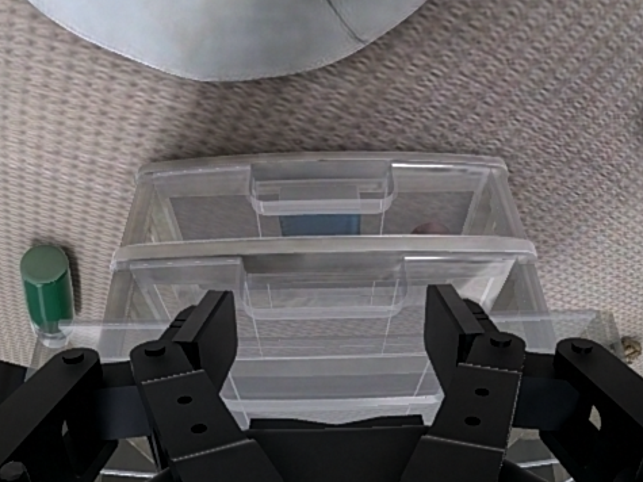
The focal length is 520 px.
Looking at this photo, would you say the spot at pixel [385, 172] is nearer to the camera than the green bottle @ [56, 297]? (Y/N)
Y

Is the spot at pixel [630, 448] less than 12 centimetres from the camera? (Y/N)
Y

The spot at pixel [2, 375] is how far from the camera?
69.3 centimetres

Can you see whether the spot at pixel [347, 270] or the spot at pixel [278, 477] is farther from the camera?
the spot at pixel [347, 270]

